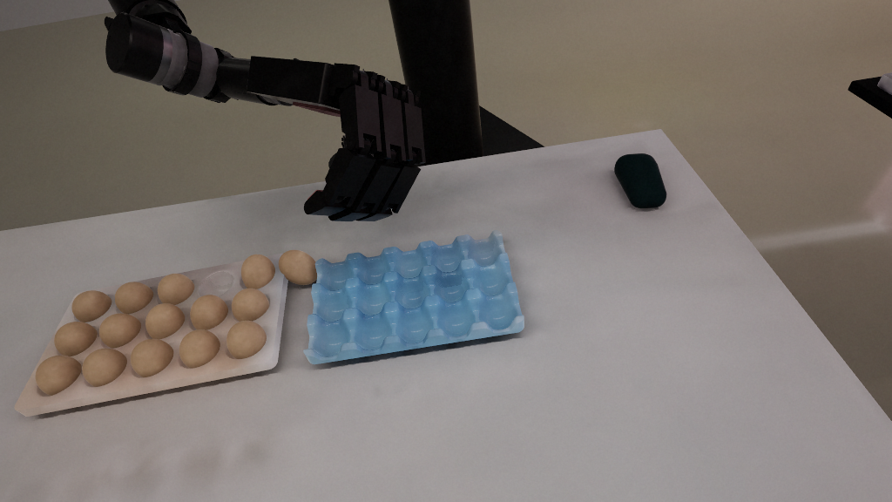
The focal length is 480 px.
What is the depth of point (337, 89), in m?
0.448
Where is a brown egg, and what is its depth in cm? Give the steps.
Pixel: (291, 263)
Opposite edges: (297, 250), (297, 283)
Span in the image = 283 - 250 = 33 px
True span ≈ 4.3 cm
Depth = focal length * true span / span in the image = 480 * 4.3 / 33 = 62.5 cm
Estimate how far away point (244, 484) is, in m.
0.455
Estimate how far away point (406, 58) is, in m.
1.035
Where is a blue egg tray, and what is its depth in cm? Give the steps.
Pixel: (423, 305)
Opposite edges: (312, 311), (513, 280)
Span in the image = sqrt((513 - 312)^2 + (311 - 280)^2) = 203 px
True span ≈ 24.0 cm
Depth = focal length * true span / span in the image = 480 * 24.0 / 203 = 56.7 cm
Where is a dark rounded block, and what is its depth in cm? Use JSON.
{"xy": [638, 189], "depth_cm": 63.0}
